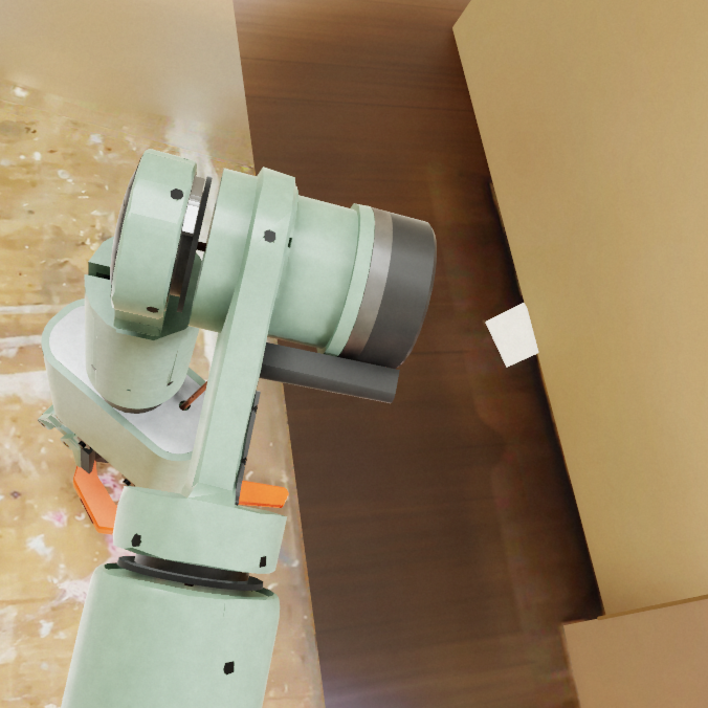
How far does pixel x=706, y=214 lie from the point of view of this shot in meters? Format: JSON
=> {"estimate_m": 1.301}
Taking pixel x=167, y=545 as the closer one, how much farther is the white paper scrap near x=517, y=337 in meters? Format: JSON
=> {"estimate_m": 1.424}
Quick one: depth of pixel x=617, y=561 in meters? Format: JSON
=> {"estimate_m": 1.481}
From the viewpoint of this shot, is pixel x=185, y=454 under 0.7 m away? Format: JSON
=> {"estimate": true}
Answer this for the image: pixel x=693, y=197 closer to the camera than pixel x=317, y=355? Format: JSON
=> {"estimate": false}
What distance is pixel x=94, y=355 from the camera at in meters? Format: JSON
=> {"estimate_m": 0.347}
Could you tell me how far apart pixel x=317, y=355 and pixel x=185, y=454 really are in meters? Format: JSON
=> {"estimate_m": 0.138}
